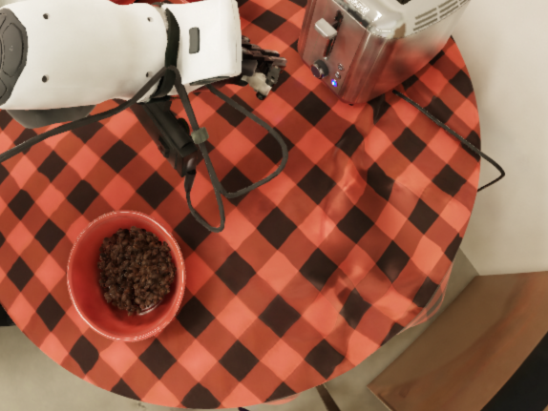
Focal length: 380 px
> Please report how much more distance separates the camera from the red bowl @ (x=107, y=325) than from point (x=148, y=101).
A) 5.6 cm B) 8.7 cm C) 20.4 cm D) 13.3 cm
D
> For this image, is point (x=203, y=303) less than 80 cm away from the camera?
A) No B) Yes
B
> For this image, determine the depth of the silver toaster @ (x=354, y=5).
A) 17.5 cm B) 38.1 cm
B
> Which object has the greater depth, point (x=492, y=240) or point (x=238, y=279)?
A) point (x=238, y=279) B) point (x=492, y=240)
B
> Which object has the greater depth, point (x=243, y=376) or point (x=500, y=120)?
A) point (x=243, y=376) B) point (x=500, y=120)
B
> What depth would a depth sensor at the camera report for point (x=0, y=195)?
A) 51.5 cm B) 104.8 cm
A
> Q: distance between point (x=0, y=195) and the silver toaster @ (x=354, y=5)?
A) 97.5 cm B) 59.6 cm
B
